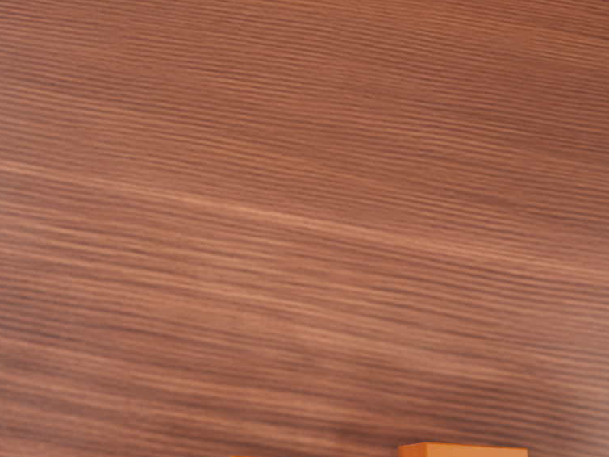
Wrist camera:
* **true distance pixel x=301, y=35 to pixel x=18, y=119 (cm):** 10
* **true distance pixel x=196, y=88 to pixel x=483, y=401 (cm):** 13
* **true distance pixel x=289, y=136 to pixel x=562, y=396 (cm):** 11
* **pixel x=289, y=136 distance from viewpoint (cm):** 19
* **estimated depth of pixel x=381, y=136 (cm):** 19
